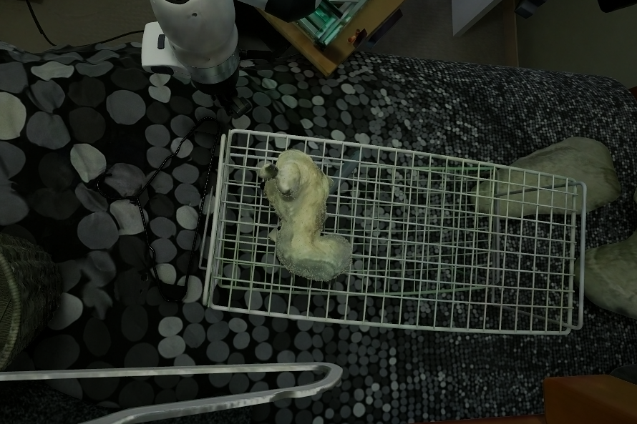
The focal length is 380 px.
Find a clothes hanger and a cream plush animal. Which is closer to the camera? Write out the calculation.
Clothes hanger: at (232, 401), depth ≈ 26.9 cm
Cream plush animal: at (306, 204), depth ≈ 47.0 cm
Depths: 26.9 < 47.0
Answer: clothes hanger
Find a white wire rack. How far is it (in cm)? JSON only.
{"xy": [223, 181], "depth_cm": 52.6}
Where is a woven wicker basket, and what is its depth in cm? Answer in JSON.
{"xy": [33, 285], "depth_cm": 61.0}
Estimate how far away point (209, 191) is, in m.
0.874
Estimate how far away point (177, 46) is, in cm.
44.3
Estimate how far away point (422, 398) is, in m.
0.898
